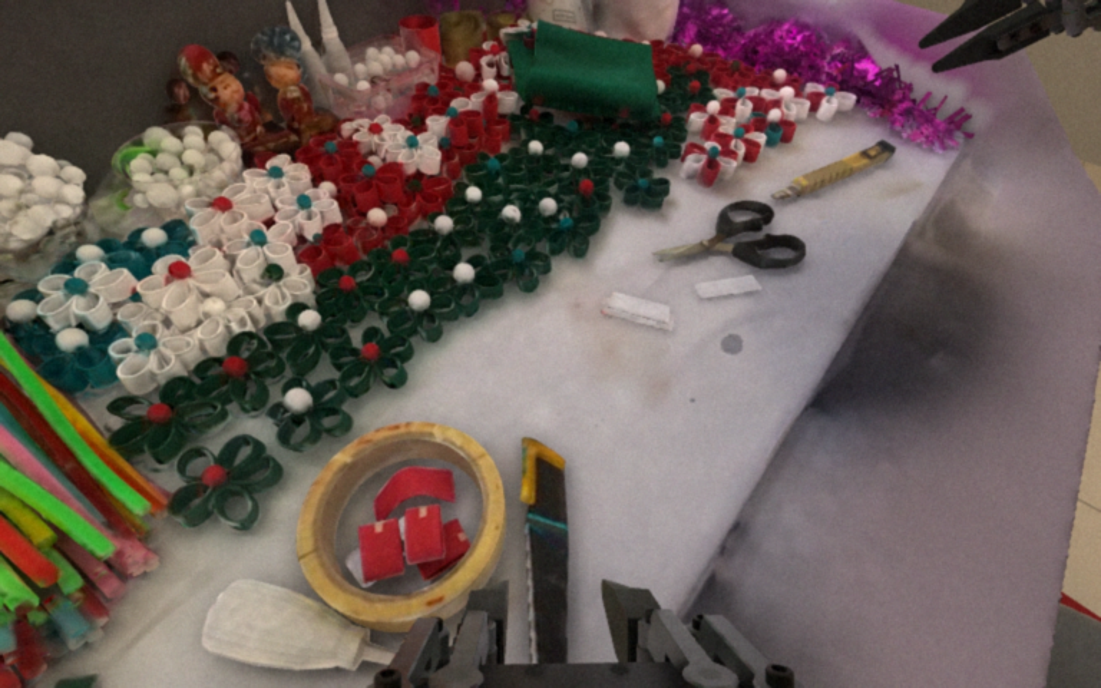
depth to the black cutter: 8.4 inches
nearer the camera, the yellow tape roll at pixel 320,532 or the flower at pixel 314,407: the yellow tape roll
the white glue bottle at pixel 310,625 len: 2.1 inches
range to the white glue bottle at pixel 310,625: 8.1 inches
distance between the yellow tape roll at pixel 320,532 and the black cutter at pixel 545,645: 4.3 inches
